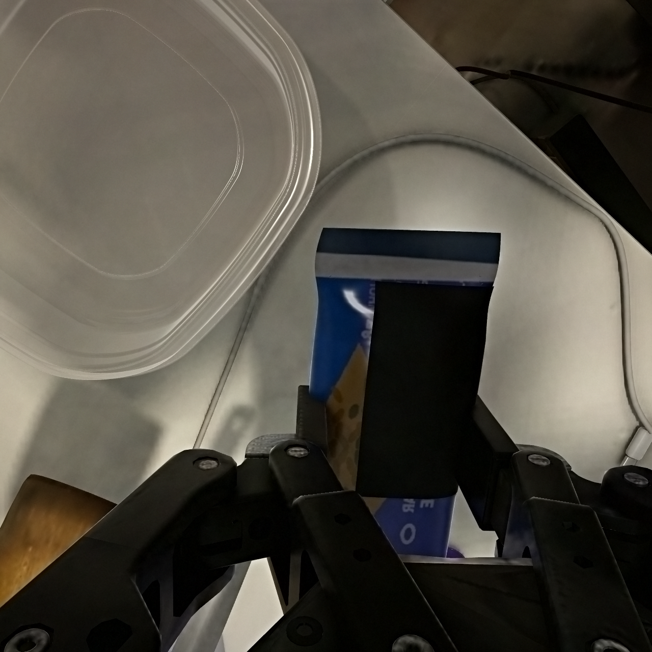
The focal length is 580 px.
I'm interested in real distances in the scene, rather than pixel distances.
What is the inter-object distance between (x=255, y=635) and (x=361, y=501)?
0.278 m

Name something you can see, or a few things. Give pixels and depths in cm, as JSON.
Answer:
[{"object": "cord", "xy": [643, 441], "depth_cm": 29.0}]

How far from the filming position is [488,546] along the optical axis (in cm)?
31.4

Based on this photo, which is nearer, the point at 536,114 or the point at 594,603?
the point at 594,603

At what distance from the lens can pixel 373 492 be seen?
0.162 meters

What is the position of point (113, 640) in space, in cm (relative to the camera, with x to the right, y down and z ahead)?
(-2.8, 4.1, 7.6)

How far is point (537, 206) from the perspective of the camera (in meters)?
0.268

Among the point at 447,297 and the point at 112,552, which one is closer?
the point at 112,552

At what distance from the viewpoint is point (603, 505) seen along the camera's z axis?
12.1 cm

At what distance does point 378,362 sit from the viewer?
0.150 m

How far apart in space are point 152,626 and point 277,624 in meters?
0.017

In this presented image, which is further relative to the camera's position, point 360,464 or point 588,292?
point 588,292

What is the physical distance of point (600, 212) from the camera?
0.265 m

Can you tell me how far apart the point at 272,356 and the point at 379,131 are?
0.118 meters

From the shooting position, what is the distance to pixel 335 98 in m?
0.258

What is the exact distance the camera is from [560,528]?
9.6 centimetres

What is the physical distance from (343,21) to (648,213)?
966 millimetres

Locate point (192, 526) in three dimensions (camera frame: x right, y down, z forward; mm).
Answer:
(-26, 40, 114)
